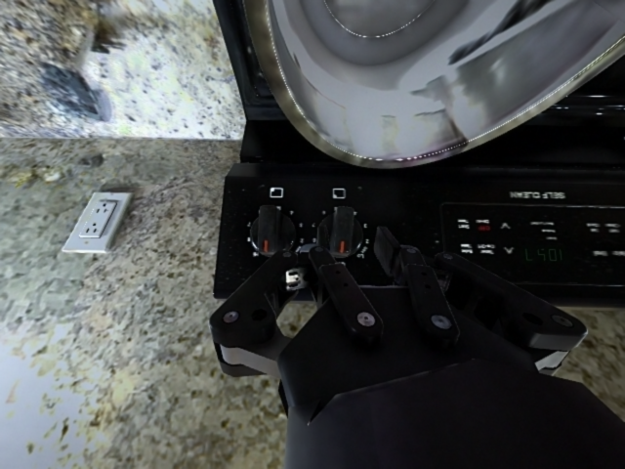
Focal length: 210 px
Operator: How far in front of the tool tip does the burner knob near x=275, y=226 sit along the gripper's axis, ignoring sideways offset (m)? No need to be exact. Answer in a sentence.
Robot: Along the gripper's pointing direction, the burner knob near x=275, y=226 lies ahead of the fingertips by 0.03 m.
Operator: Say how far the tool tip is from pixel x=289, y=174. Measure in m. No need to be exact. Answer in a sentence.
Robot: Measured from the fingertips, pixel x=289, y=174 is 0.13 m away.
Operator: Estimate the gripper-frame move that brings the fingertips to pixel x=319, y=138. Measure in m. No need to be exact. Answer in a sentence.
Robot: The end effector reaches pixel x=319, y=138 with its fingertips after moving 0.02 m left, 0.07 m up and 0.03 m forward.
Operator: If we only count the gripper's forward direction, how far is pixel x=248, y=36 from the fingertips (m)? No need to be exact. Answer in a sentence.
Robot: To be level with pixel x=248, y=36, the gripper must still advance 0.18 m.
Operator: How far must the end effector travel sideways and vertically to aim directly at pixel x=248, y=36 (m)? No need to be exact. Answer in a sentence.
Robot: To point right at pixel x=248, y=36, I need to shift 0.11 m left and 0.18 m up.
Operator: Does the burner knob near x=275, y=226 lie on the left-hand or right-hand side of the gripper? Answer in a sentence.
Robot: In this image, the burner knob near x=275, y=226 sits on the gripper's left.
